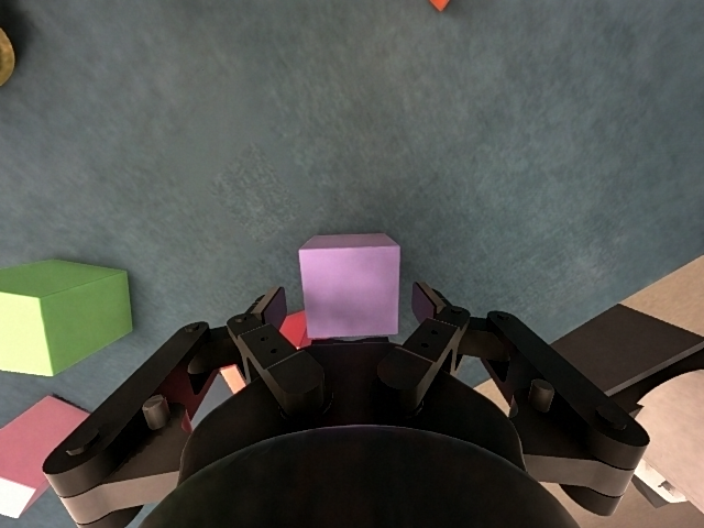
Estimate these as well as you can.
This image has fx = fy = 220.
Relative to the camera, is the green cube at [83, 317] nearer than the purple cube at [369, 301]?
No.
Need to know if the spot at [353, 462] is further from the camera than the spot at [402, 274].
No.
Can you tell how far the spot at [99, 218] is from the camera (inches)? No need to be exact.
8 inches.
